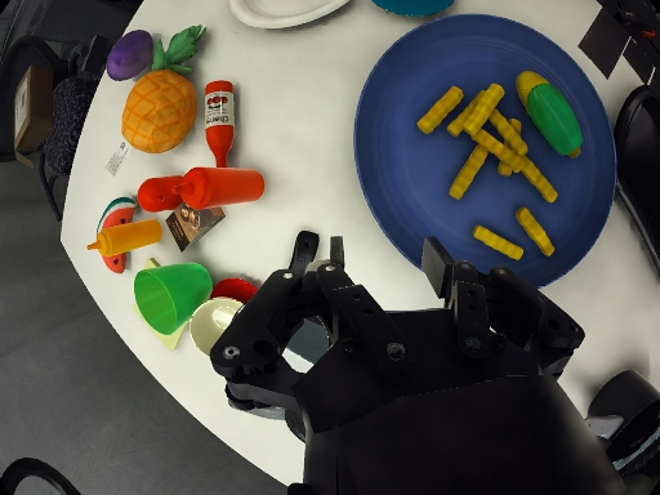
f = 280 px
which one closer to gripper, the red ketchup bottle seen at (233, 191) or the toy pineapple seen at (147, 129)?
Answer: The red ketchup bottle
Question for the scene: gripper goes 50mm ahead in its facing direction — is the small printed box seen at (186, 226) still beyond it?
Answer: Yes
Please say if the green cup seen at (181, 293) is on the left or right of the tool.
Answer: Left
The orange mustard bottle seen at (128, 233): left or right of the hand?
Answer: Left
Is the small printed box seen at (186, 226) further left than the gripper is?
Answer: Yes
